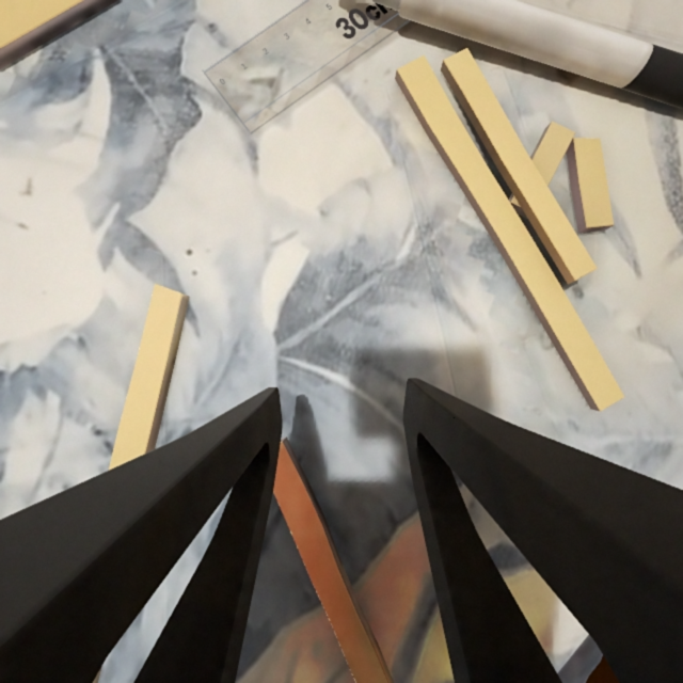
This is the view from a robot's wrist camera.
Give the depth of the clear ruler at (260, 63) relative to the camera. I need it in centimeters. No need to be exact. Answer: ~11 cm
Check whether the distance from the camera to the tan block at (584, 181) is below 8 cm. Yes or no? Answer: no
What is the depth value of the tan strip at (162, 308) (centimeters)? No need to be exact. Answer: ~10 cm
